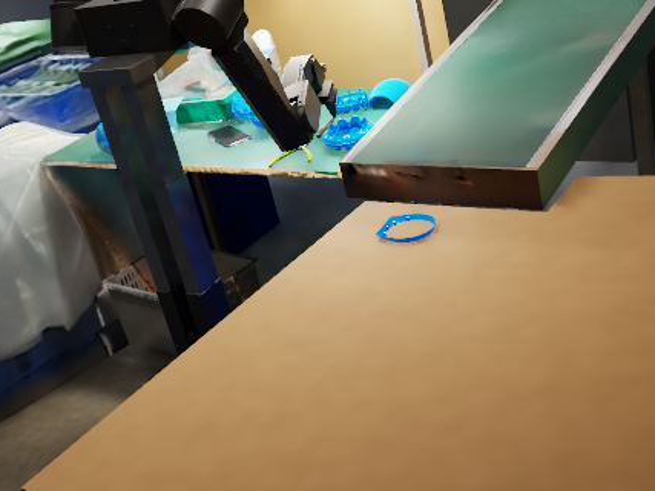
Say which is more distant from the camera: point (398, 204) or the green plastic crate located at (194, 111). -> the green plastic crate located at (194, 111)
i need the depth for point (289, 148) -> 240 cm
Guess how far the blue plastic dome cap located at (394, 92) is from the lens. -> 283 cm
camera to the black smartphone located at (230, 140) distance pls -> 287 cm
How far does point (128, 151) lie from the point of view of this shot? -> 229 cm
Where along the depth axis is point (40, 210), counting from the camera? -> 320 cm
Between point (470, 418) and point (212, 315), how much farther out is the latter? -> 95 cm
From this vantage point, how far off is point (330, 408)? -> 157 cm
